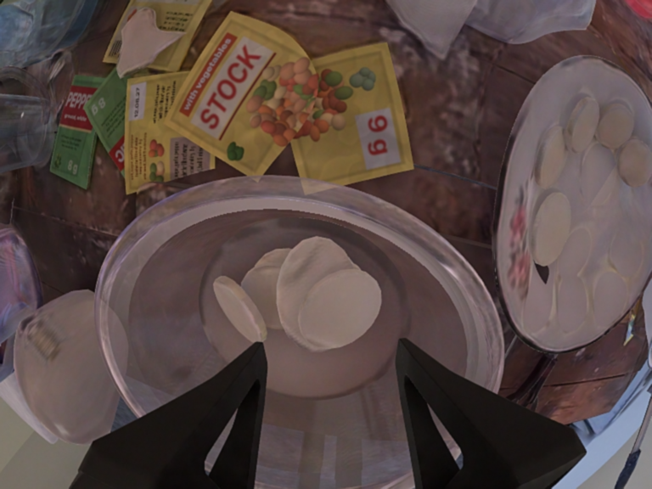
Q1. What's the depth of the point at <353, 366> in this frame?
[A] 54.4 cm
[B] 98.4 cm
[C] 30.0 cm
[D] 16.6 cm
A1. D

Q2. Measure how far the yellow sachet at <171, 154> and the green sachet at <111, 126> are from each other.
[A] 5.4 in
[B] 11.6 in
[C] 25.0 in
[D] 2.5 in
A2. D

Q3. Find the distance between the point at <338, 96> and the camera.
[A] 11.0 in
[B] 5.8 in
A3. B

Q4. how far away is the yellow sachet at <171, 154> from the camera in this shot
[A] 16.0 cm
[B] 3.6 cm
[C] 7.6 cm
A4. A

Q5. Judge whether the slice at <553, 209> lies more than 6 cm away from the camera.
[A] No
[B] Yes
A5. B

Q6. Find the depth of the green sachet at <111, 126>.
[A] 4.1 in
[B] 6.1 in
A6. B

